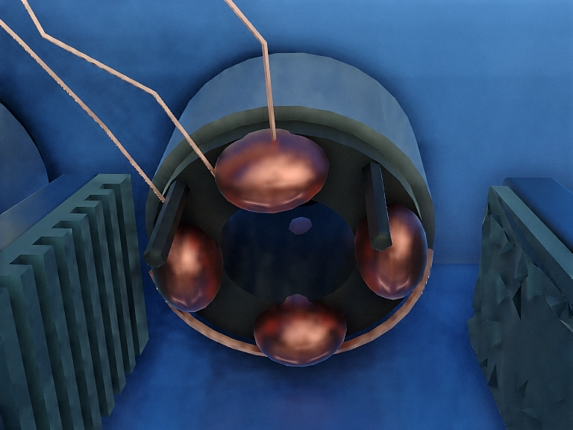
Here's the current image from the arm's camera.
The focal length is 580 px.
does the camera sit more than 3.1 cm from point column 137, row 250
(yes/no)
Answer: yes
does the camera sit more than 10 cm from the copper coil @ column 291, row 125
(yes/no)
Answer: no
does the camera sit more than 10 cm from point column 301, row 273
(yes/no)
Answer: no
does the camera sit more than 3 cm from point column 278, row 251
(yes/no)
Answer: yes
does the camera sit more than 3.1 cm from point column 412, row 7
(yes/no)
Answer: yes
does the camera sit more than 10 cm from point column 239, row 103
(yes/no)
Answer: no
